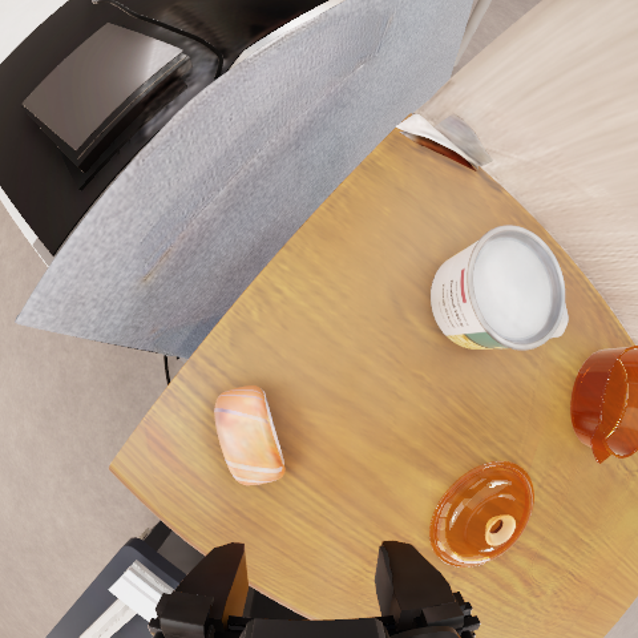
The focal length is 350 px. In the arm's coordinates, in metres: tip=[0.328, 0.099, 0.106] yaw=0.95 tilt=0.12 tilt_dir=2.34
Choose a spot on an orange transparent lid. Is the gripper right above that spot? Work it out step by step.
Orange transparent lid: pixel (479, 497)
Going straight down, the gripper lands at: (307, 484)
Error right in the picture ~ 0.110 m
Error up in the picture ~ -0.013 m
Picture right, in the arm's axes = (cos(yaw), sin(yaw)) = (cos(0.95), sin(0.95)) = (0.582, 0.813)
Picture up, in the arm's axes = (-sin(yaw), cos(yaw)) = (-0.813, 0.582)
Move = error right * picture right + error up * picture up = 0.110 * (0.582, 0.813) + (-0.013) * (-0.813, 0.582) = (0.075, 0.082) m
Goal = tip + move = (0.328, 0.099) + (0.075, 0.082) = (0.403, 0.181) m
Distance to move = sqrt(0.075**2 + 0.082**2) = 0.111 m
Lined up (within 0.02 m)? 0.111 >= 0.02, so no
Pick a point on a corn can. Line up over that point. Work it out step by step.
Corn can: pixel (464, 320)
Going straight down, the gripper lands at: (307, 484)
Error right in the picture ~ 0.082 m
Error up in the picture ~ 0.100 m
Picture right, in the arm's axes = (cos(yaw), sin(yaw)) = (cos(0.95), sin(0.95)) = (0.582, 0.813)
Picture up, in the arm's axes = (-sin(yaw), cos(yaw)) = (-0.813, 0.582)
Move = error right * picture right + error up * picture up = 0.082 * (0.582, 0.813) + 0.100 * (-0.813, 0.582) = (-0.034, 0.125) m
Goal = tip + move = (0.328, 0.099) + (-0.034, 0.125) = (0.294, 0.224) m
Distance to move = sqrt((-0.034)**2 + 0.125**2) = 0.130 m
Lined up to begin with (within 0.02 m)? 0.130 >= 0.02, so no
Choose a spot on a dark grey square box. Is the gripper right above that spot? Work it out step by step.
Dark grey square box: pixel (80, 89)
Going straight down, the gripper lands at: (307, 484)
Error right in the picture ~ -0.184 m
Error up in the picture ~ 0.284 m
Picture right, in the arm's axes = (cos(yaw), sin(yaw)) = (cos(0.95), sin(0.95)) = (0.582, 0.813)
Picture up, in the arm's axes = (-sin(yaw), cos(yaw)) = (-0.813, 0.582)
Move = error right * picture right + error up * picture up = -0.184 * (0.582, 0.813) + 0.284 * (-0.813, 0.582) = (-0.338, 0.016) m
Goal = tip + move = (0.328, 0.099) + (-0.338, 0.016) = (-0.010, 0.115) m
Distance to move = sqrt((-0.338)**2 + 0.016**2) = 0.338 m
Lined up (within 0.02 m)? 0.338 >= 0.02, so no
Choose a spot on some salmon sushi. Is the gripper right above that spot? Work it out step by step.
Salmon sushi: pixel (235, 427)
Going straight down, the gripper lands at: (307, 484)
Error right in the picture ~ -0.039 m
Error up in the picture ~ 0.044 m
Picture right, in the arm's axes = (cos(yaw), sin(yaw)) = (cos(0.95), sin(0.95)) = (0.582, 0.813)
Picture up, in the arm's axes = (-sin(yaw), cos(yaw)) = (-0.813, 0.582)
Move = error right * picture right + error up * picture up = -0.039 * (0.582, 0.813) + 0.044 * (-0.813, 0.582) = (-0.058, -0.006) m
Goal = tip + move = (0.328, 0.099) + (-0.058, -0.006) = (0.270, 0.093) m
Distance to move = sqrt((-0.058)**2 + (-0.006)**2) = 0.058 m
Lined up (within 0.02 m)? 0.058 >= 0.02, so no
